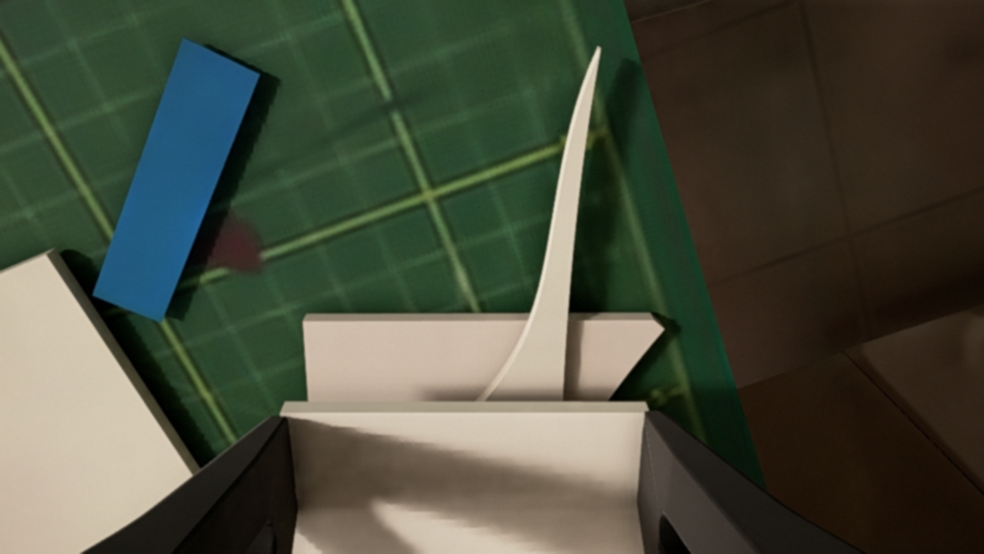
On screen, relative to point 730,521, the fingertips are higher.
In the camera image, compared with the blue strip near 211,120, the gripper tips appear lower.
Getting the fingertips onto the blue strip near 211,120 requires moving 0.037 meters to the left, 0.041 meters up and 0.026 meters forward.
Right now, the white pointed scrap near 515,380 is 0.018 meters from the gripper tips.
